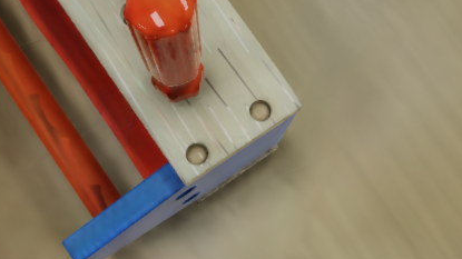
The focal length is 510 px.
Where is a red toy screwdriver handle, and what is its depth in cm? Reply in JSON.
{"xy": [171, 30], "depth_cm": 16.8}
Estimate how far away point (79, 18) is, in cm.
24.6
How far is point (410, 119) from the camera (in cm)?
38.0
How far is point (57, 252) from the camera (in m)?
0.341
